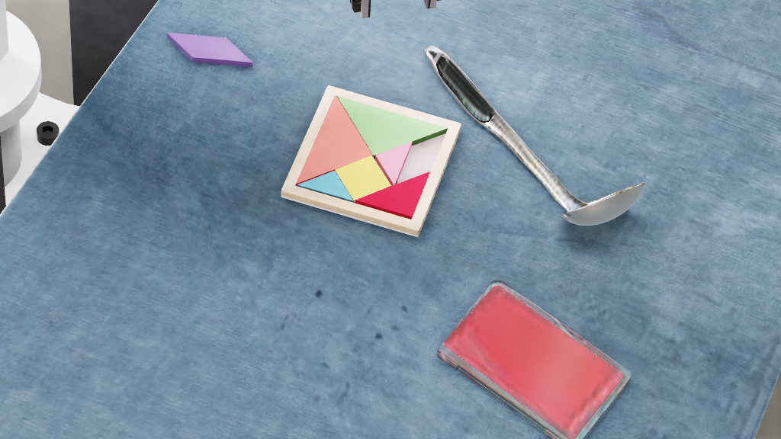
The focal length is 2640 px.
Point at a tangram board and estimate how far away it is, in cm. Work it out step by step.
Location: (430, 151)
Edge pixels: (303, 140), (440, 180)
Apparent size = sqrt((440 - 303)^2 + (180 - 140)^2) = 143 px
True size ≈ 11.6 cm
Distance = focal length * true size / apparent size = 2640 * 11.6 / 143 = 214.2 cm
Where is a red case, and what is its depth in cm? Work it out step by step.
Location: (591, 382)
Edge pixels: (465, 314), (604, 415)
Apparent size = sqrt((604 - 465)^2 + (415 - 314)^2) = 172 px
True size ≈ 13.6 cm
Distance = focal length * true size / apparent size = 2640 * 13.6 / 172 = 208.7 cm
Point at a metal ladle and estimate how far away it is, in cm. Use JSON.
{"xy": [455, 76], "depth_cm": 218.6}
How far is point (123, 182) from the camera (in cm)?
210.7
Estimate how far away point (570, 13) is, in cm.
225.0
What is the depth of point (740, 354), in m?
2.044
